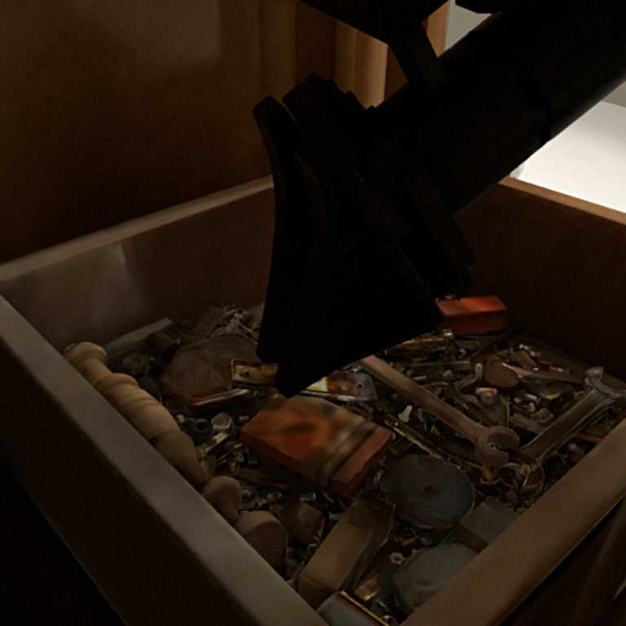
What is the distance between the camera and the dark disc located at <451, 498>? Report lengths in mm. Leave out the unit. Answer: 334
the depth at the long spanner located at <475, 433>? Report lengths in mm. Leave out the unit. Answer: 364
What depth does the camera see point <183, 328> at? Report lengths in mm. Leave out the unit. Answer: 445
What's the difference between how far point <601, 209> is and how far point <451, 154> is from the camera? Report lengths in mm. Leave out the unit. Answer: 150
